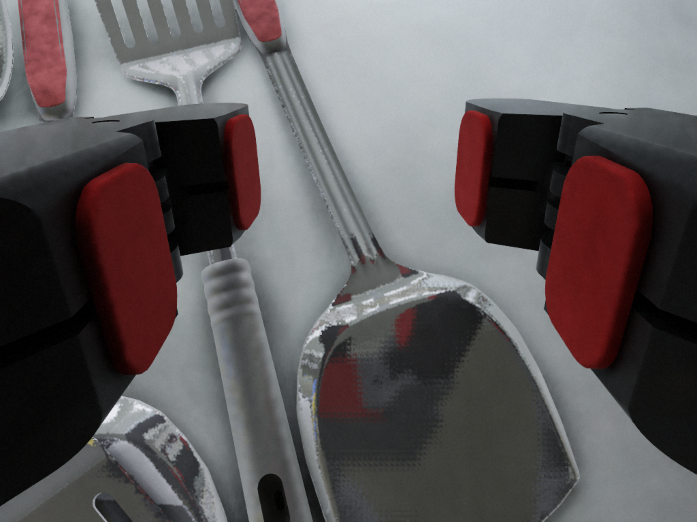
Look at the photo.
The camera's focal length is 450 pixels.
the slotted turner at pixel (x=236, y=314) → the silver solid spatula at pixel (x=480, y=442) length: 9.9 centimeters
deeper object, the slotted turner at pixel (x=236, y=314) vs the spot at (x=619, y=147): the slotted turner at pixel (x=236, y=314)
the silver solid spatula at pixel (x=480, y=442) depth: 15.4 centimeters
